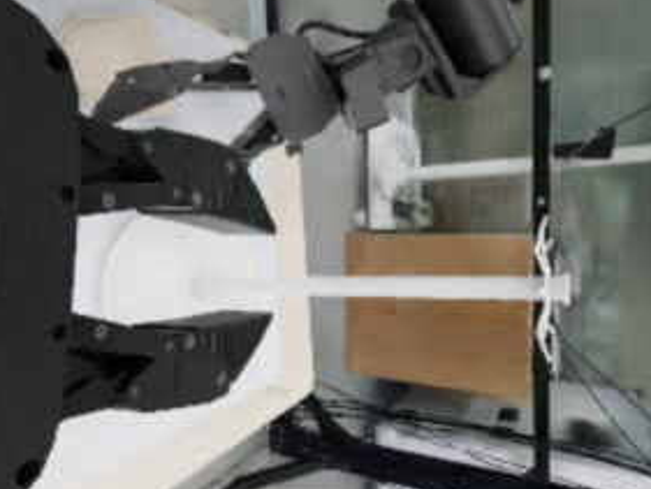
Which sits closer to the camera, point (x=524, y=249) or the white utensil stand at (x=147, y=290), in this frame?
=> The white utensil stand at (x=147, y=290).
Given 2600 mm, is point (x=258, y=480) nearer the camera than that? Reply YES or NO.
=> YES.
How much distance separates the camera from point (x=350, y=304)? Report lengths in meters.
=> ~2.019 m.
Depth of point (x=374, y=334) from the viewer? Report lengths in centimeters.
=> ~196.7 cm.
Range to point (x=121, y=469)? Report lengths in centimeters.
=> ~48.2 cm.
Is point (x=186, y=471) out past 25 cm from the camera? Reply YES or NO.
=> YES.
